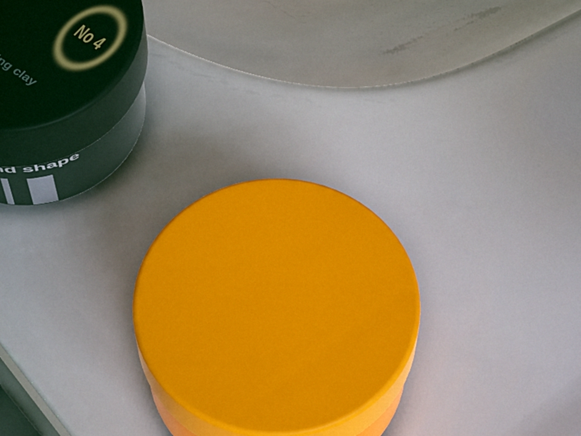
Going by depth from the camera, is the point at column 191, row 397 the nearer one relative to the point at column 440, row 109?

yes

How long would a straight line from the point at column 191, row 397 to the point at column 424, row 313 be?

roughly 8.6 cm

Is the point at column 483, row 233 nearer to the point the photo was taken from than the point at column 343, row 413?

no

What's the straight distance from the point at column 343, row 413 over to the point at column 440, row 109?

roughly 12.7 cm

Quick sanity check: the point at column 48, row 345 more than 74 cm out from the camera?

no

